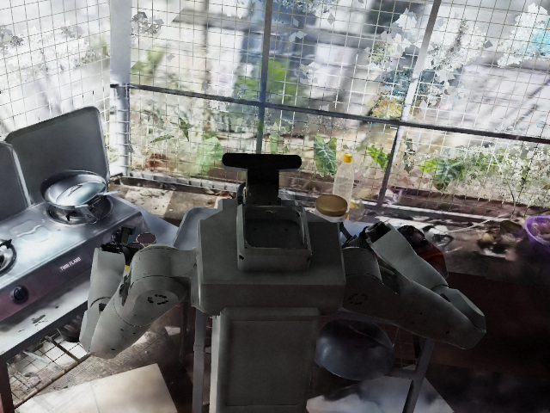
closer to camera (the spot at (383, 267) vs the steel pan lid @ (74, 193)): The spot at (383, 267)
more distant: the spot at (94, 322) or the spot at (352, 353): The spot at (352, 353)
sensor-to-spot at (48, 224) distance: 7.8 feet
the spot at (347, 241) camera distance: 7.1 feet
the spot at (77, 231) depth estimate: 7.7 feet
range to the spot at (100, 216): 8.0 feet
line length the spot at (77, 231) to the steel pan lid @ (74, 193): 0.5 feet
